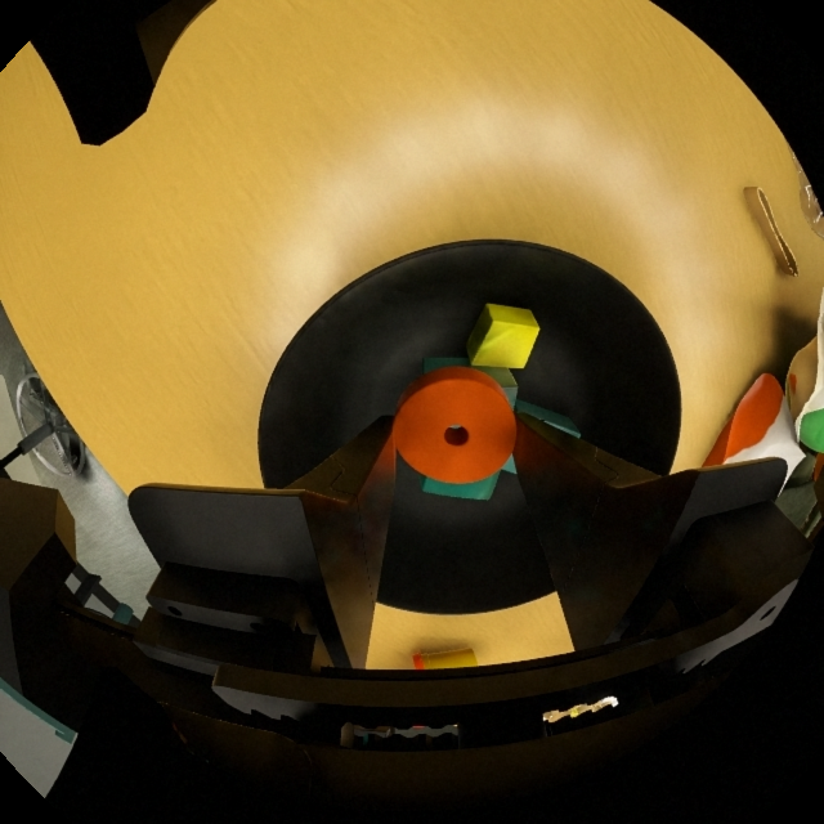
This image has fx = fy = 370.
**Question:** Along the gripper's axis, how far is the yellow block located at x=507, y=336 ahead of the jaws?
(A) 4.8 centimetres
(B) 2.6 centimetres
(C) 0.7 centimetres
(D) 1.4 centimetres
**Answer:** (A) 4.8 centimetres

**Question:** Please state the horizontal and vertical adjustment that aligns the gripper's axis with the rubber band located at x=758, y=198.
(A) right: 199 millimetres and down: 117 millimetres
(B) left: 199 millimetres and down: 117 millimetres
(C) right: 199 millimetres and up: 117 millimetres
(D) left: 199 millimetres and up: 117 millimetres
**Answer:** (C) right: 199 millimetres and up: 117 millimetres

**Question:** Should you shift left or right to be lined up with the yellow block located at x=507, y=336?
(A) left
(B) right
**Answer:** (B) right

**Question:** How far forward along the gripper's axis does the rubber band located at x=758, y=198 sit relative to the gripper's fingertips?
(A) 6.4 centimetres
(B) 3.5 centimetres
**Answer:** (A) 6.4 centimetres

